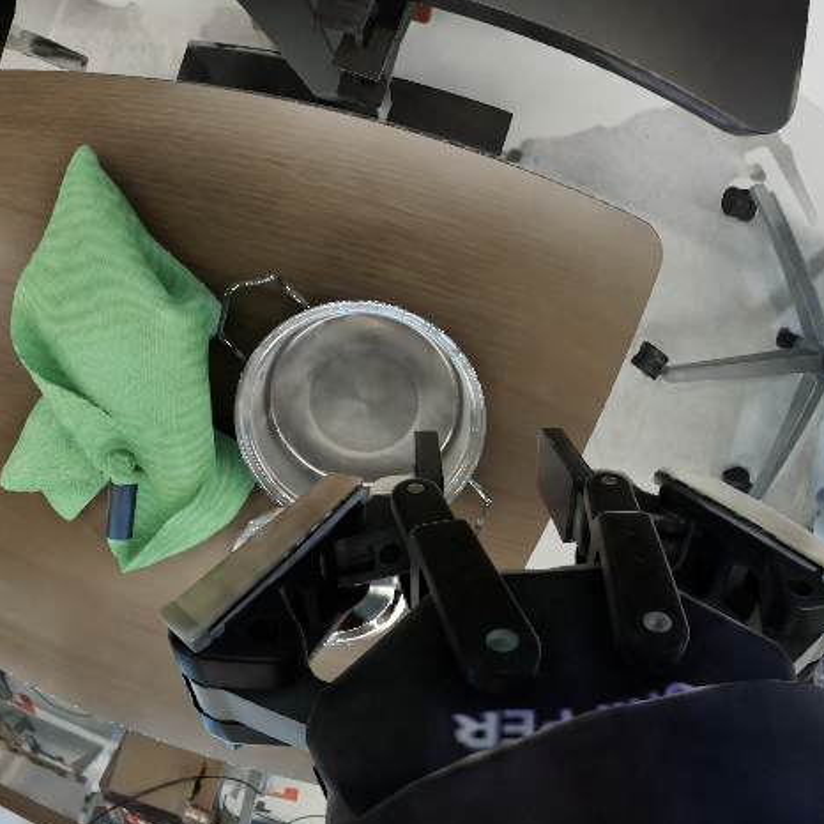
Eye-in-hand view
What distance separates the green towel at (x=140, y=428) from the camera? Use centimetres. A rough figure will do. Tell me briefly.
Depth: 19 centimetres.
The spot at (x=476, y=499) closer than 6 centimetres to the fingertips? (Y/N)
N
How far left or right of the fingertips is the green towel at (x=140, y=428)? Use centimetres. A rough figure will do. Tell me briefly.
Approximately 13 centimetres left.
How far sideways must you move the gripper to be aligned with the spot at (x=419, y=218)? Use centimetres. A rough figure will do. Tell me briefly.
2 centimetres left to line up with the spot at (x=419, y=218).
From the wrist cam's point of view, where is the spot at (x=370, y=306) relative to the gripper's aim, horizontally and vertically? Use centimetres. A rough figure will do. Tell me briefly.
About 4 centimetres left and 4 centimetres up.
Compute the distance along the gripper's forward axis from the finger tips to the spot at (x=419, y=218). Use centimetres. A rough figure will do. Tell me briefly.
6 centimetres from the fingertips.
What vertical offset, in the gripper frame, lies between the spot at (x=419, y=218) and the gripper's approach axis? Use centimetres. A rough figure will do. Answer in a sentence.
You need 8 centimetres up.
